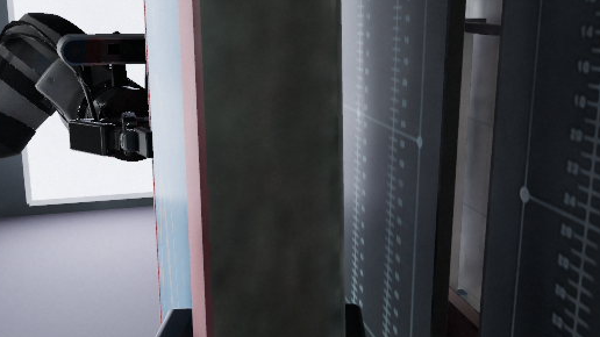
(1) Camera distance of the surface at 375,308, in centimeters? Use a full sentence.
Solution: Measured from the camera, the surface at 375,308 is 70.9 cm away.
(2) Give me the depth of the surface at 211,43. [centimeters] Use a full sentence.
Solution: Measured from the camera, the surface at 211,43 is 10.1 cm away.
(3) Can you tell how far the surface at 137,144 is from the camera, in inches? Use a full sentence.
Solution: From the viewpoint of this photo, the surface at 137,144 is 20.7 in away.
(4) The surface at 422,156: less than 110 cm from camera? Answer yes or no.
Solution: Yes
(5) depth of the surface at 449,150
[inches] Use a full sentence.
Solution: The z-distance from the camera to the surface at 449,150 is 20.8 in.
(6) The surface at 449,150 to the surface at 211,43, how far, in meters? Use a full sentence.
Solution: Measured point to point, the surface at 449,150 and the surface at 211,43 are 0.452 m apart.
